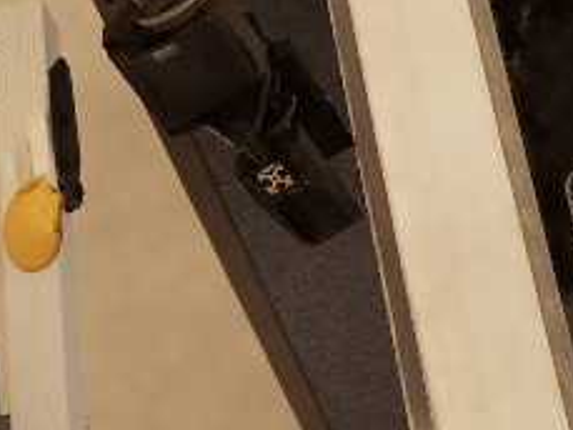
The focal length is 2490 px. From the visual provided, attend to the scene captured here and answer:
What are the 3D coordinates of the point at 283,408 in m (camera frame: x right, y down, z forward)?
(-0.002, 0.130, 1.672)

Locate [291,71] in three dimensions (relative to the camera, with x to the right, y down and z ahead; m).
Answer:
(0.002, -0.058, 1.001)

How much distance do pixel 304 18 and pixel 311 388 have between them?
0.342 m

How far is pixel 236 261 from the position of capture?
142.9 cm

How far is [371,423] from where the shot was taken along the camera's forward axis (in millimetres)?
1587

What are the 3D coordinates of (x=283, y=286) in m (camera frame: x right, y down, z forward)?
(-0.001, 0.042, 1.457)

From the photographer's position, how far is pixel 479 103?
933 millimetres

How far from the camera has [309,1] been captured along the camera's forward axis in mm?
1265

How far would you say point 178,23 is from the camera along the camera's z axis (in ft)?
3.100

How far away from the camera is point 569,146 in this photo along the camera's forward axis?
0.908 metres

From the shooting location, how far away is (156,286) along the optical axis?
1747 mm

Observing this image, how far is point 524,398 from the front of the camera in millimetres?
864

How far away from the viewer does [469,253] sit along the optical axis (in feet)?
2.953
